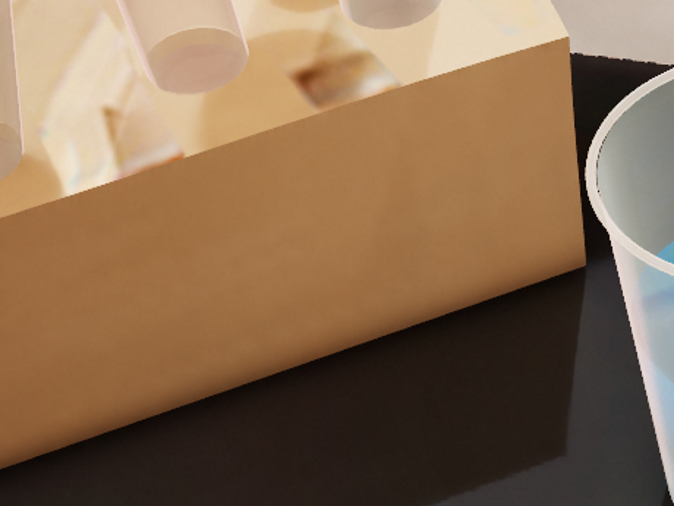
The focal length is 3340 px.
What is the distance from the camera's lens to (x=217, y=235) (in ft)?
2.28

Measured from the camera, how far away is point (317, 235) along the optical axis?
706 mm

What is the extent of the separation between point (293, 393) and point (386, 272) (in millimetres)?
33

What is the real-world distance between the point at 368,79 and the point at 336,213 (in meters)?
0.03

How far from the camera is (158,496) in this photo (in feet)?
2.32

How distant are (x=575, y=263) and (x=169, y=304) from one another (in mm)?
97

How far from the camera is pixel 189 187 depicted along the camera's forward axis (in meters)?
0.68

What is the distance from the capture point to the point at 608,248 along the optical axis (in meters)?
0.75

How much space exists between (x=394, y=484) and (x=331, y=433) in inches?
0.85

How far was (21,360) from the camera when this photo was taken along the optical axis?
699mm

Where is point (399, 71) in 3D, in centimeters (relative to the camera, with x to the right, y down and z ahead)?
(1.3, -3.7, 68.9)

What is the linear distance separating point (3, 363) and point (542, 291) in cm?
12.4

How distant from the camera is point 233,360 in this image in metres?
0.72

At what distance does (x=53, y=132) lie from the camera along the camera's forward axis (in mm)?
687

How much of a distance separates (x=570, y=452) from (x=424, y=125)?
76 millimetres

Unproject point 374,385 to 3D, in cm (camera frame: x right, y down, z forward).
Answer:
(0.8, 2.9, 72.6)

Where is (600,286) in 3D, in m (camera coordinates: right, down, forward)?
(0.058, 0.007, 0.741)

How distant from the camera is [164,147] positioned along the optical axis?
0.68m

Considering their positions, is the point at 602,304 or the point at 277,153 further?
the point at 602,304
